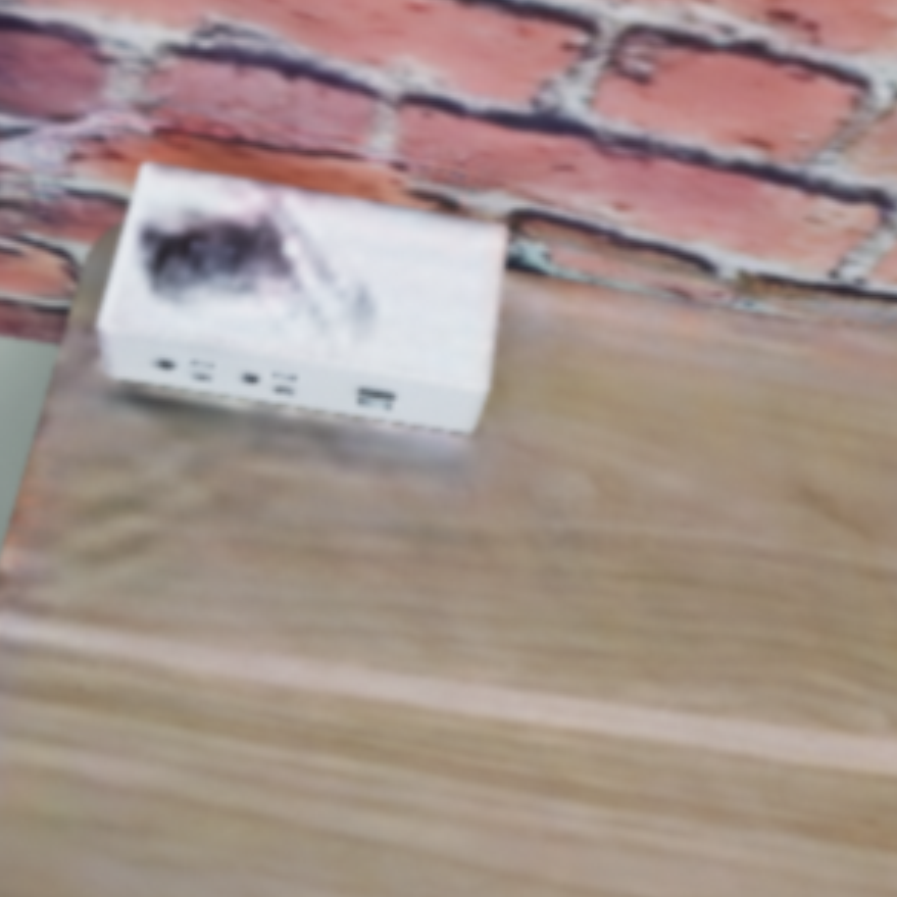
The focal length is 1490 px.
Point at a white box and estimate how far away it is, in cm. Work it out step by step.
Location: (240, 246)
Edges: (113, 267), (495, 328)
Size in pixels = √((495 - 113)² + (328 - 267)²) = 387 px
Physical size ≈ 13.8 cm
Depth = focal length · physical size / size in pixels = 1490 · 13.8 / 387 = 53.1 cm
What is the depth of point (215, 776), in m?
0.502
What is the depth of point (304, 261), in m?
0.546
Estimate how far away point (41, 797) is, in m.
0.489
